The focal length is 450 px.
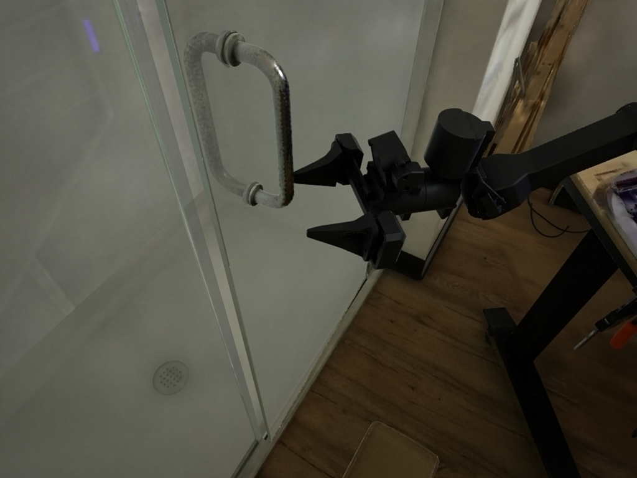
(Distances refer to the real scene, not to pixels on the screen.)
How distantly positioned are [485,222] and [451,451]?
3.139ft

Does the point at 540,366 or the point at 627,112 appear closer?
the point at 627,112

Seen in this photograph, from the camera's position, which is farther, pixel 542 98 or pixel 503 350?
pixel 542 98

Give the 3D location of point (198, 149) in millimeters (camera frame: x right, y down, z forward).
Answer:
(-123, -92, 458)

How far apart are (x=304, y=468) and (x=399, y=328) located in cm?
55.2

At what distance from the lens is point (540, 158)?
552 millimetres

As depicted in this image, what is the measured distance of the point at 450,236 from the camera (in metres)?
1.830

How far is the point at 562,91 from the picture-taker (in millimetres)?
1736

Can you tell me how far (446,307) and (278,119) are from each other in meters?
1.301

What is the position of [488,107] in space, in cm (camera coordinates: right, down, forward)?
(53.4, -41.4, 140.4)

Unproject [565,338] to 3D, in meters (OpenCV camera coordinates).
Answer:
(0.851, 0.344, 1.539)

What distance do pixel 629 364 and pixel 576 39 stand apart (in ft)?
3.743

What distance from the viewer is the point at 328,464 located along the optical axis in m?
1.272

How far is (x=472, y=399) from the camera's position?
1.398 meters

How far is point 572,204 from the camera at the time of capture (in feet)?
6.253

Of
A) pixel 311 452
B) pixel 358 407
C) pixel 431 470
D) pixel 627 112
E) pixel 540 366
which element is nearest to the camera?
pixel 627 112

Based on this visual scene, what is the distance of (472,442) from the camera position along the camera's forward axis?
4.320ft

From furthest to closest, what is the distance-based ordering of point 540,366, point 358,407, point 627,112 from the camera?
point 540,366 → point 358,407 → point 627,112

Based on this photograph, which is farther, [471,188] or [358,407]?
[358,407]

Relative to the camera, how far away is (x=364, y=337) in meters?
1.530

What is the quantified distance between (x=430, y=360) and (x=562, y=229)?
0.861m

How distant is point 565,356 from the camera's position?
1497mm

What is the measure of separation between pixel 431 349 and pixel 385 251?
44.09 inches
